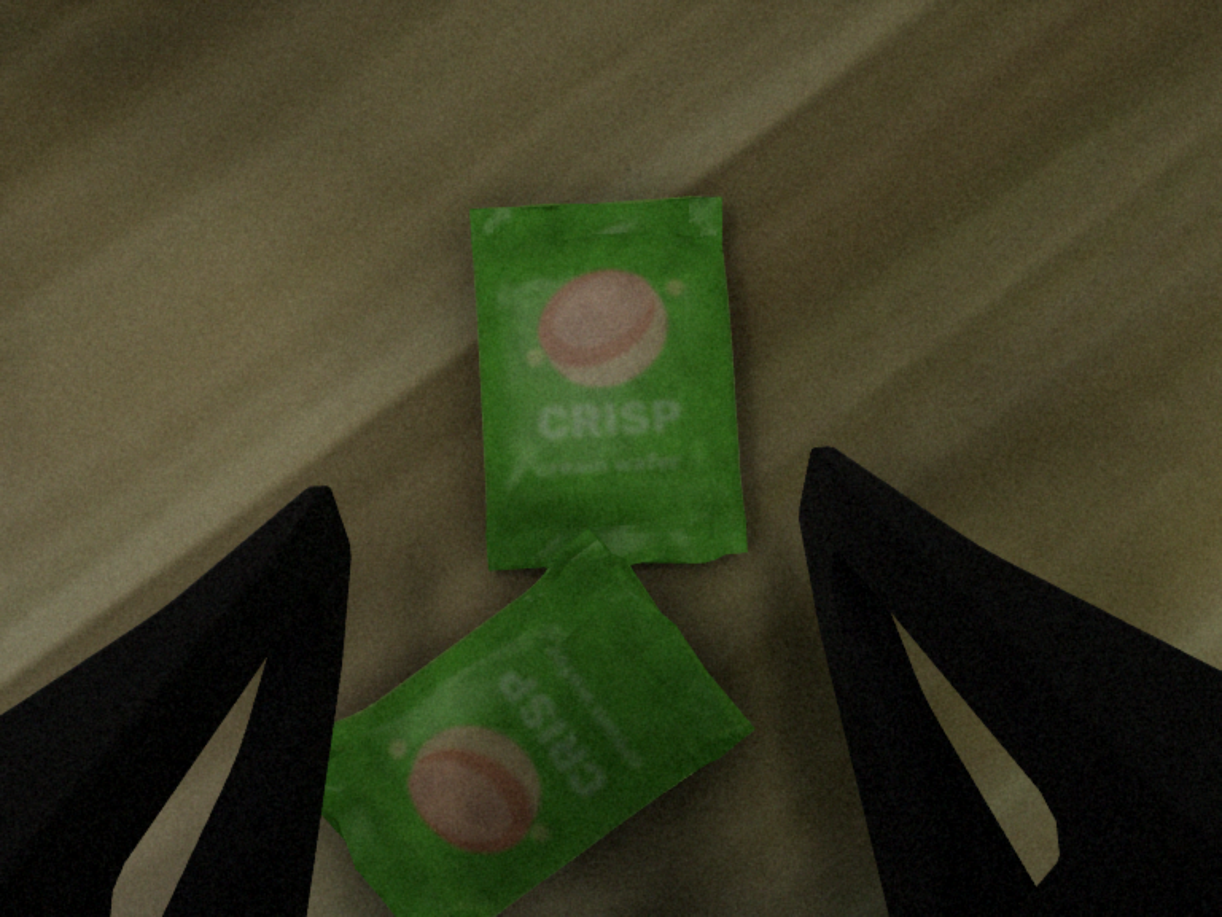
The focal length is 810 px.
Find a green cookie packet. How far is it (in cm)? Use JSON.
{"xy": [568, 355], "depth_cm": 15.3}
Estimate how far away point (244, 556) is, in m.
0.09
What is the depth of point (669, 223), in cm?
16.2
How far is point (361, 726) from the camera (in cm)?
14.9
